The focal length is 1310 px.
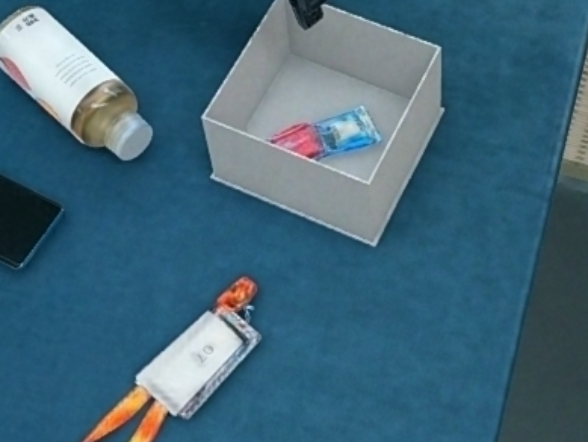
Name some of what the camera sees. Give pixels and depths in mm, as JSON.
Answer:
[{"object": "white badge", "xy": [192, 383], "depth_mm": 1098}, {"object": "smartphone", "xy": [27, 215], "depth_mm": 1176}, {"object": "drink bottle", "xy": [67, 84], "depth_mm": 1182}, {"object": "candy packet", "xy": [363, 132], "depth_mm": 1210}]

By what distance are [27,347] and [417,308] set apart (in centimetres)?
33.7

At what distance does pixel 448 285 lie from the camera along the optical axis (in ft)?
3.768

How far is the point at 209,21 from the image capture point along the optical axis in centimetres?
129.5

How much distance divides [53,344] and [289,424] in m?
0.215

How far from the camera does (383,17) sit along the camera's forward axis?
1295mm

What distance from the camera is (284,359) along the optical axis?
1116mm

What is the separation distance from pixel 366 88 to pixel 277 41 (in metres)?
0.097

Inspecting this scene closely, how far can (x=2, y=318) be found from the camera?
1.137 m

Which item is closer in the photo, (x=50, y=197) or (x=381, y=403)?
(x=381, y=403)

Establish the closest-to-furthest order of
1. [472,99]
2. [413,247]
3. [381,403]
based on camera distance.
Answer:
[381,403] < [413,247] < [472,99]

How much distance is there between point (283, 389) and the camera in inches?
43.38

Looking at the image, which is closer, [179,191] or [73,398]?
[73,398]

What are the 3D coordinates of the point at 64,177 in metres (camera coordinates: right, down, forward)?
(-0.212, -0.040, 1.207)

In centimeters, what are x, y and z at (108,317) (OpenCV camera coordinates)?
(-16.1, 8.3, 113.7)

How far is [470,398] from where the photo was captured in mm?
1096

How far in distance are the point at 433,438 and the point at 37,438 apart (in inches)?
12.81

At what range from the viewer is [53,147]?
1224 millimetres
